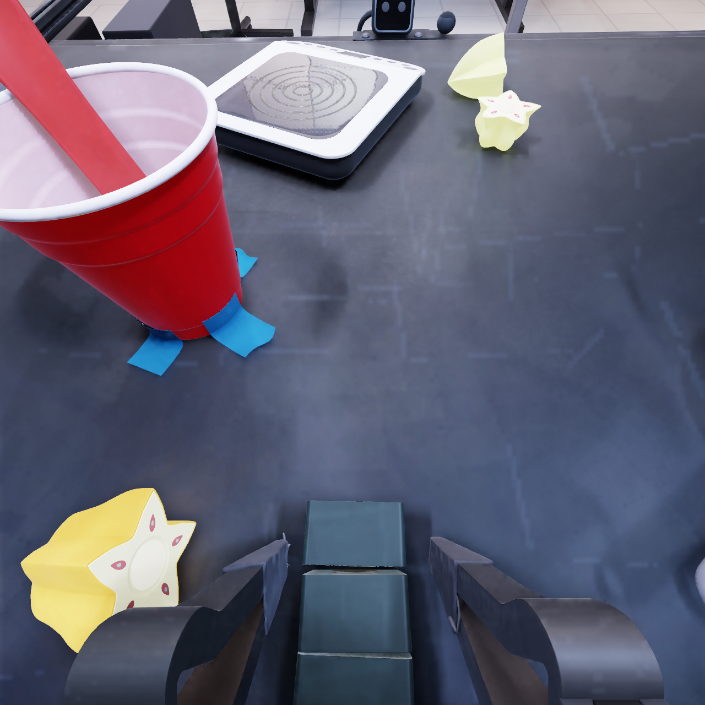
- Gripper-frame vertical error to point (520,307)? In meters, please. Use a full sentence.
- The TCP, moving up or down in the tool frame to center on point (520,307), needs to go 0.109 m up.
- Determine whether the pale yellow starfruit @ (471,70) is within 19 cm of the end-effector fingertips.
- No
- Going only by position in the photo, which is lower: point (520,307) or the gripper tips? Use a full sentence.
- In the photo, the gripper tips appear lower than point (520,307).
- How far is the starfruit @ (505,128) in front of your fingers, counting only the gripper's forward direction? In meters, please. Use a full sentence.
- For the fingertips to be even with the starfruit @ (505,128), the arm must advance 0.147 m.
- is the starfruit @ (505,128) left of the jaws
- No
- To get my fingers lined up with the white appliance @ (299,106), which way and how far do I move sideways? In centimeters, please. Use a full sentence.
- In the left-right direction, the white appliance @ (299,106) is displaced from the claw by 4.5 cm left.
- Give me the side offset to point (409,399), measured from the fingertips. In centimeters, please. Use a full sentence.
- For the fingers to line up with point (409,399), the hand should shift 2.9 cm right.
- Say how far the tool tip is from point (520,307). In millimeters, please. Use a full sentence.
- Right now, point (520,307) is 171 mm from the gripper tips.
